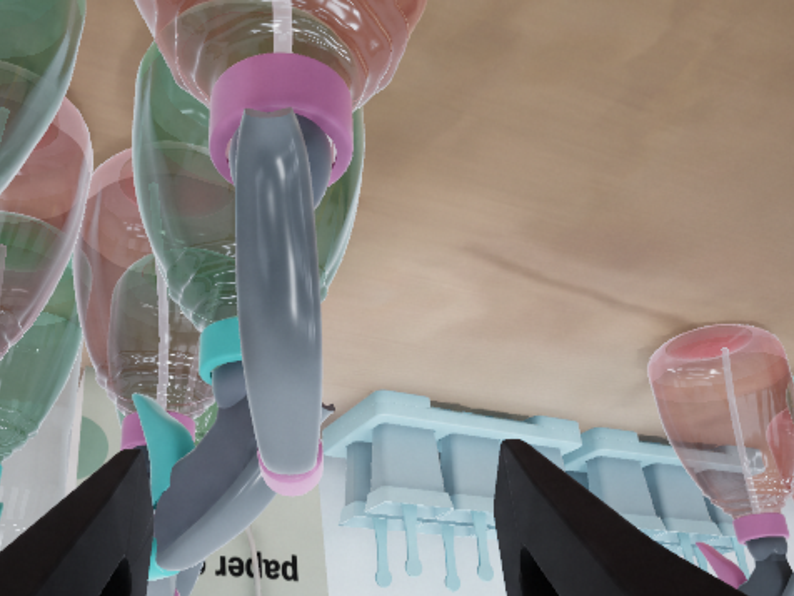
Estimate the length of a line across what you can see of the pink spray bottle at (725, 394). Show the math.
Actual size ≈ 12.0 cm
Opposite edges: (705, 326), (760, 513)
Size in the image = √((760 − 705)² + (513 − 326)²) = 195 px
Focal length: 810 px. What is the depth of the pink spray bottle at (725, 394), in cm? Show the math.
Depth = focal length × actual size / size in the image = 810 × 12.0 / 195 = 49.8 cm
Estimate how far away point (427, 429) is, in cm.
64.6
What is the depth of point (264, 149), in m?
0.125
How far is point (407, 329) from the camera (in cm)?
53.7
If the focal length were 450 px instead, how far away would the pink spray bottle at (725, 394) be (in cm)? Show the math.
Depth = focal length × actual size / size in the image = 450 × 12.0 / 195 = 27.7 cm
